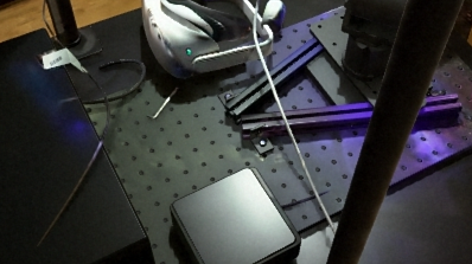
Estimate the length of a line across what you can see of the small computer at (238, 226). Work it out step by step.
Actual size ~ 12.1 cm
Endpoints: (188, 253), (280, 205)
Apparent size = sqrt((280 - 188)**2 + (253 - 205)**2) = 104 px
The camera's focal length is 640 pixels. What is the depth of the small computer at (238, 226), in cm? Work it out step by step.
Distance = focal length * actual size / apparent size = 640 * 12.1 / 104 = 74.5 cm
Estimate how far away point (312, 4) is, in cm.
103.2
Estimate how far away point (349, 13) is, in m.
0.83
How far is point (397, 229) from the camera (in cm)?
79.6
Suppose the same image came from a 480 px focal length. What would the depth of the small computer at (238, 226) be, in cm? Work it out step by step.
Distance = focal length * actual size / apparent size = 480 * 12.1 / 104 = 55.8 cm
